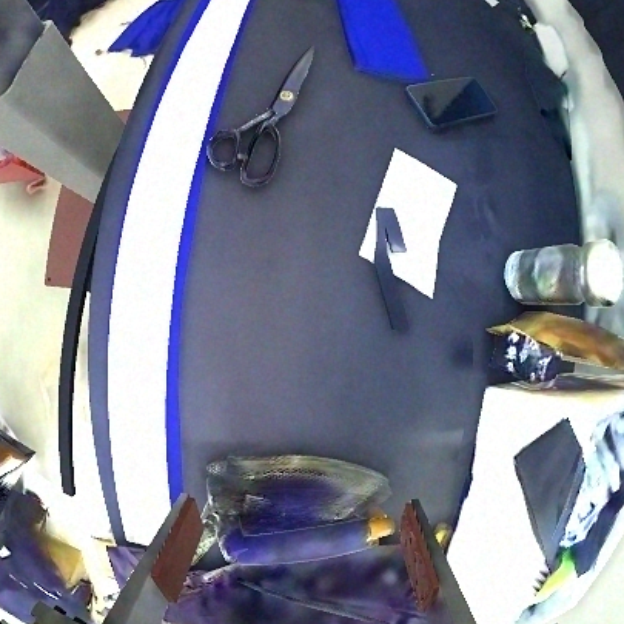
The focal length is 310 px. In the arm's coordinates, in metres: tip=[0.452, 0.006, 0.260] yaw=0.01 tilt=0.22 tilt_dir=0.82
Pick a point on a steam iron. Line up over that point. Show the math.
Steam iron: at (244, 501)
Spot straight below the gripper: (278, 384)
Gap right in the picture ≈ -0.042 m
Gap up in the picture ≈ -0.122 m
Picture right, in the arm's axes = (cos(yaw), sin(yaw)) = (cos(0.01), sin(0.01)) = (1.000, 0.010)
Picture up, in the arm's axes = (-sin(yaw), cos(yaw)) = (-0.010, 1.000)
Move = gap right × picture right + gap up × picture up = -0.042 × (1.000, 0.010) + (-0.122) × (-0.010, 1.000) = (-0.041, -0.122) m
Goal = tip + move = (0.452, 0.006) + (-0.041, -0.122) = (0.411, -0.116) m
Distance to move = √((-0.041)² + (-0.122)²) = 0.129 m
Lined up to begin with (within 0.02 m)? 0.129 ≥ 0.02, so no
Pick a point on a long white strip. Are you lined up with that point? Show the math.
Long white strip: at (147, 230)
Spot straight below the gripper: (278, 384)
Gap right in the picture ≈ -0.152 m
Gap up in the picture ≈ 0.174 m
Picture right, in the arm's axes = (cos(yaw), sin(yaw)) = (cos(0.01), sin(0.01)) = (1.000, 0.010)
Picture up, in the arm's axes = (-sin(yaw), cos(yaw)) = (-0.010, 1.000)
Move = gap right × picture right + gap up × picture up = -0.152 × (1.000, 0.010) + 0.174 × (-0.010, 1.000) = (-0.154, 0.172) m
Goal = tip + move = (0.452, 0.006) + (-0.154, 0.172) = (0.298, 0.178) m
Distance to move = √((-0.154)² + 0.172²) = 0.231 m
Lined up (within 0.02 m)? 0.231 ≥ 0.02, so no
